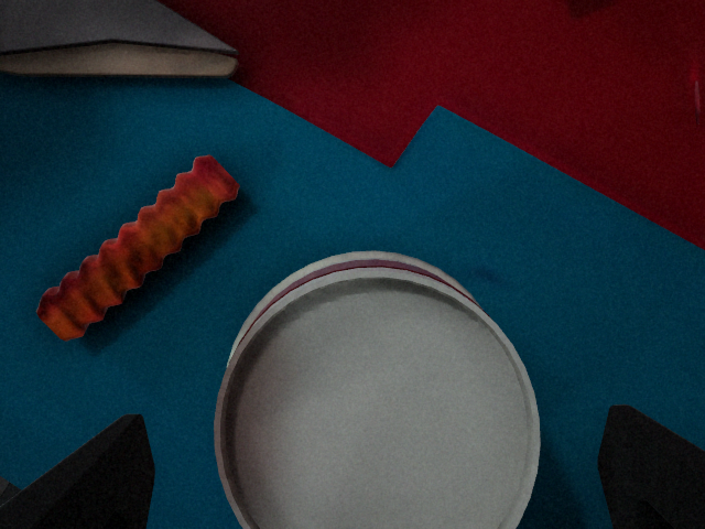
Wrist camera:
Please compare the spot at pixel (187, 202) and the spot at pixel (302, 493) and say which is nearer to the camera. The spot at pixel (302, 493).
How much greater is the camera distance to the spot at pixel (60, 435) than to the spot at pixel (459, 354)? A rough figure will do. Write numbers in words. Seven centimetres.
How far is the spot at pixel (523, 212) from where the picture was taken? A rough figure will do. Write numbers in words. Eighteen centimetres.
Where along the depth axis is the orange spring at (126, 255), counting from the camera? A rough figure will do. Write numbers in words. Seventeen centimetres.
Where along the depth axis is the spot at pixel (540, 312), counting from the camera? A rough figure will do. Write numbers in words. Eighteen centimetres.
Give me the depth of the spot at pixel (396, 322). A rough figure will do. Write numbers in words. Eleven centimetres.
